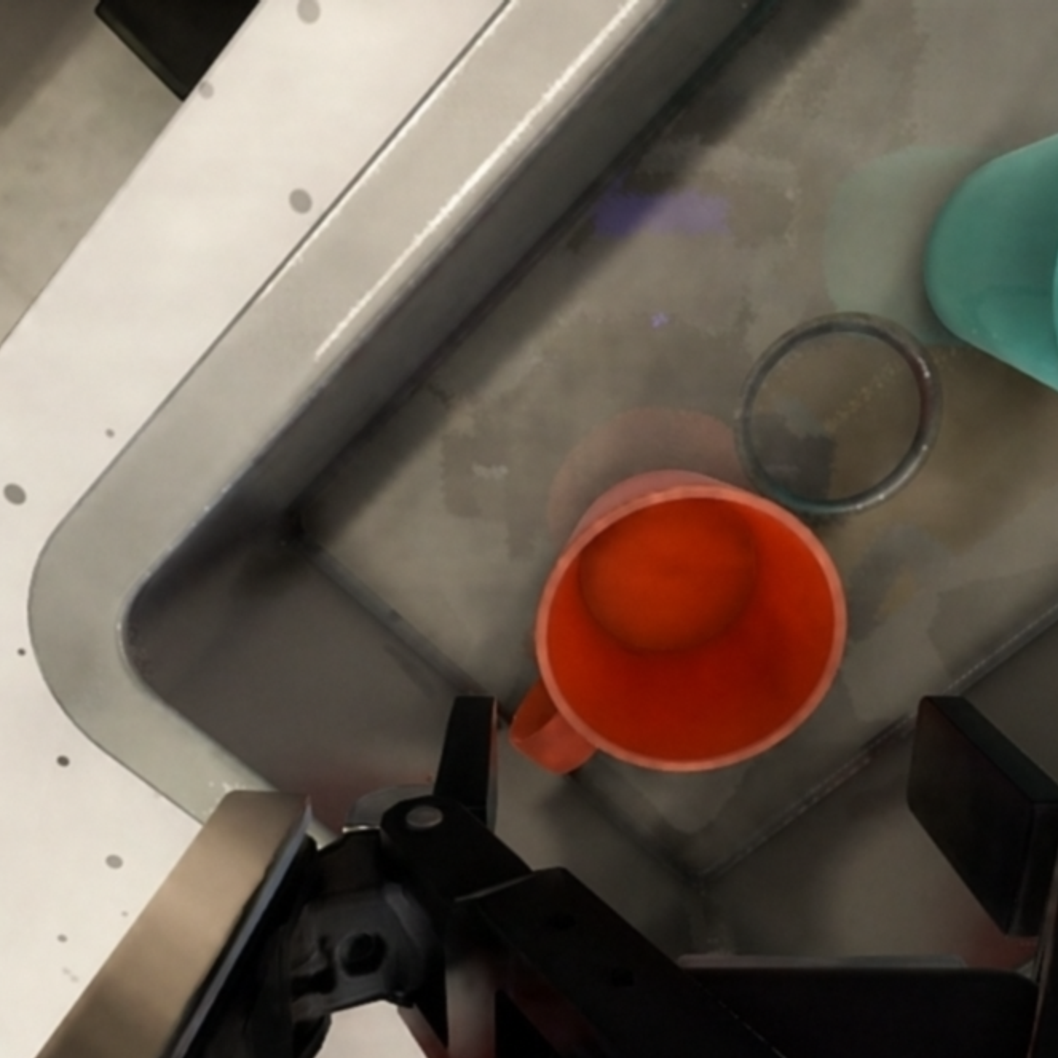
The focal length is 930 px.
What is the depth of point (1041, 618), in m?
0.218
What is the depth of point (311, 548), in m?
0.212
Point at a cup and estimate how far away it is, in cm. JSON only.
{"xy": [631, 663], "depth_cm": 21.1}
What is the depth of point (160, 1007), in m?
0.077
